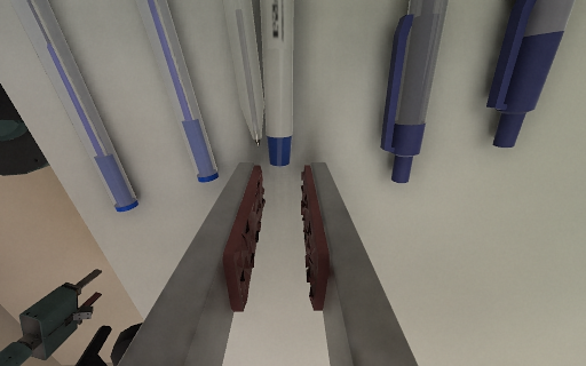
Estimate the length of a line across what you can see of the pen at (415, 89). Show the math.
True size ≈ 1.2 cm
Edge pixels: (388, 84), (431, 93)
Size in the image = sqrt((431 - 388)^2 + (93 - 84)^2) = 44 px
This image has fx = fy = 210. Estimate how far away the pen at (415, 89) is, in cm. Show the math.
Distance = focal length * true size / size in the image = 210 * 1.2 / 44 = 5.7 cm
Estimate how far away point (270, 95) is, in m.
0.063
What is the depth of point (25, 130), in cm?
53.1
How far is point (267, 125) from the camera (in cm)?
6.8
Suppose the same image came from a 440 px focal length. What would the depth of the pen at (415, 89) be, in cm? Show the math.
Distance = focal length * true size / size in the image = 440 * 1.2 / 44 = 12.0 cm
